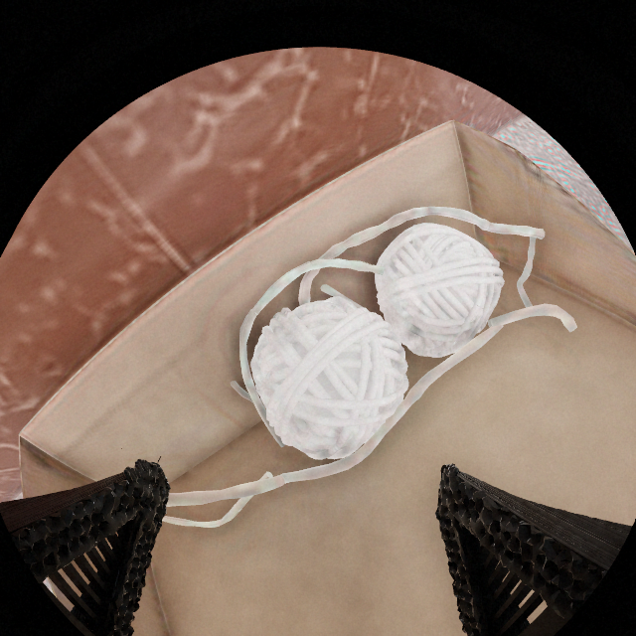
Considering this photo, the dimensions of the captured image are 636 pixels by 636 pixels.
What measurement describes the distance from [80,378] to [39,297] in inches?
1.79

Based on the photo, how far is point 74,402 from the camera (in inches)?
5.17

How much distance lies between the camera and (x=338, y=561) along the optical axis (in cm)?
11.8

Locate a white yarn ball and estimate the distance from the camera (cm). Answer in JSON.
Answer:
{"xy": [308, 388], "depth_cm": 12.0}

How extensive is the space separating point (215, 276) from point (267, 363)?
1.90 inches

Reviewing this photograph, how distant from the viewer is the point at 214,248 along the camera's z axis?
0.564 feet

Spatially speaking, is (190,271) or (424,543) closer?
(424,543)

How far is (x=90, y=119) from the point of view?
0.036 ft

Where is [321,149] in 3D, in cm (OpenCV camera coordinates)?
(0.2, -9.5, 16.4)

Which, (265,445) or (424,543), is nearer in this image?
(424,543)

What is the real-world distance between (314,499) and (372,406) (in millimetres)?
67

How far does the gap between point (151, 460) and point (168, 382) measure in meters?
0.066

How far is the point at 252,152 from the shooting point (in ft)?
0.454

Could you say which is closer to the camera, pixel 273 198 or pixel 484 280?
pixel 484 280

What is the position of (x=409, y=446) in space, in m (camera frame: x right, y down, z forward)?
(0.046, 0.065, 0.148)

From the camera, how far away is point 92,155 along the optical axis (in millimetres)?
88

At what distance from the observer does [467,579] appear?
0.059 meters

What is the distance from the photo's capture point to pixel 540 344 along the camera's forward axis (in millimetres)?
151
